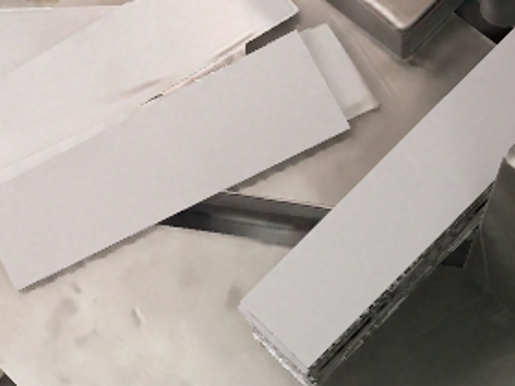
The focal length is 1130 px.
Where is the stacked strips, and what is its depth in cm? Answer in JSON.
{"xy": [335, 285], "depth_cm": 43.0}
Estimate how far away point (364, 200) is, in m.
0.44
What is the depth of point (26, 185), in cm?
55.1
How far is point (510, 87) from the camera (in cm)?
44.2
